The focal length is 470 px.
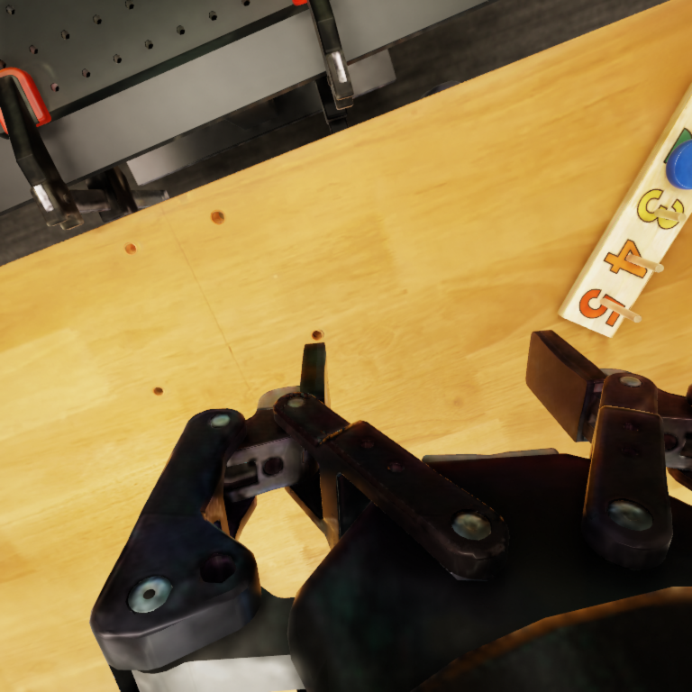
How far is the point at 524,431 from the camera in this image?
18.58 inches

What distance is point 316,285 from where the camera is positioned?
0.413 m

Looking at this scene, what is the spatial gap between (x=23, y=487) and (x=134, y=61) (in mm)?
409

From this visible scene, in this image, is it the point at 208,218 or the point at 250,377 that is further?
the point at 250,377

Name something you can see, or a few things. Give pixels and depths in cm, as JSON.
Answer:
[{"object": "wooden peg holder", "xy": [624, 235], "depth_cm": 39.6}]

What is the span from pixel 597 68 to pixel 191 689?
0.451 m

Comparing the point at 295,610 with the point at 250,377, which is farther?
the point at 250,377

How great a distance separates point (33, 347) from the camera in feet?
1.387

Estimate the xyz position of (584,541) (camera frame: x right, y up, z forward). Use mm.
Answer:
(40, -33, 79)

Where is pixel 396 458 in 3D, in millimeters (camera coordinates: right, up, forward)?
(10, -22, 91)

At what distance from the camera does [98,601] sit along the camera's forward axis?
0.230 ft

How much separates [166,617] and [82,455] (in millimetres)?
464

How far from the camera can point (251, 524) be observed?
0.499m

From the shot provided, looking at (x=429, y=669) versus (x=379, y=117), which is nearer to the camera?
(x=429, y=669)

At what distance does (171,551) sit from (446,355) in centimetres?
38.4

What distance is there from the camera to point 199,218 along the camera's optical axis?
390 mm

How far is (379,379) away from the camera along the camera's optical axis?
447 millimetres

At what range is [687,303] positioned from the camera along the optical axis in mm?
432
